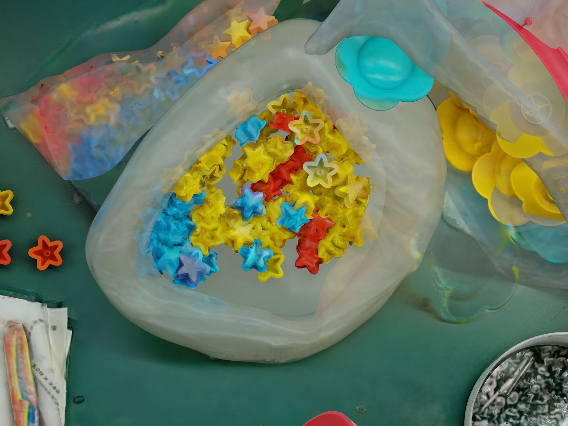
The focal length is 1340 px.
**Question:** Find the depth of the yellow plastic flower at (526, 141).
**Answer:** Approximately 1.010 m.

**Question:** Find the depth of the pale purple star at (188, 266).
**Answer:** Approximately 1.023 m.

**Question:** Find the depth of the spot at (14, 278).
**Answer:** Approximately 1.061 m.

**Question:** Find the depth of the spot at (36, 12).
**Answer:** Approximately 1.091 m.

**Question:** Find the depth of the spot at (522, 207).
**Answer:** Approximately 1.055 m.

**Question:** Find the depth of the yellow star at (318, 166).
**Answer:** Approximately 1.043 m.

